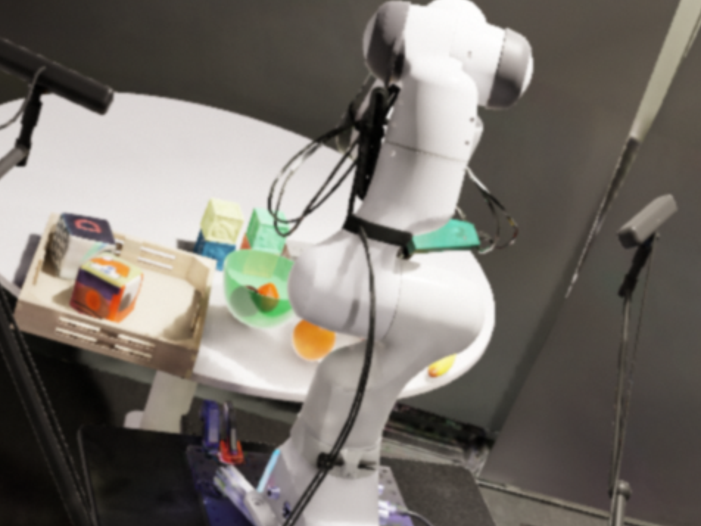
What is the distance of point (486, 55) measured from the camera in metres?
2.489

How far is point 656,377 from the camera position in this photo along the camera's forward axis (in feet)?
13.986

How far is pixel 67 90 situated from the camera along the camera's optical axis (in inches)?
91.69

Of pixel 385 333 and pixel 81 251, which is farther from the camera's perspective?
pixel 81 251

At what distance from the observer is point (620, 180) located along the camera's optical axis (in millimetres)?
4092

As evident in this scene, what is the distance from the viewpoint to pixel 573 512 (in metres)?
4.431

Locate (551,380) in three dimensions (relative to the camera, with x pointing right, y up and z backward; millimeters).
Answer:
(436, -255, -4267)

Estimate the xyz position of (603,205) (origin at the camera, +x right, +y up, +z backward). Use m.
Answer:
(0.529, 0.120, -4.120)

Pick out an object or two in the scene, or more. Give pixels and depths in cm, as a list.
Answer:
- open wooden box (174, 327): 310.7 cm

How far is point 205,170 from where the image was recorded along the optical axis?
3.641m

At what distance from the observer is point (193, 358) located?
297.9 centimetres

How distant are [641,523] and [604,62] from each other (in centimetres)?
111.6

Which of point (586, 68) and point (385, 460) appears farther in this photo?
point (586, 68)

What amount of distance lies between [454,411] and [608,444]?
349 millimetres

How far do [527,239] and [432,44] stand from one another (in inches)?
66.67

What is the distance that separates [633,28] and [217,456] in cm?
158.1

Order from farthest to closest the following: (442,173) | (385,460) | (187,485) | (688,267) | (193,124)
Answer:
(688,267), (193,124), (385,460), (187,485), (442,173)

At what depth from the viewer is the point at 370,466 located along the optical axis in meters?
2.549
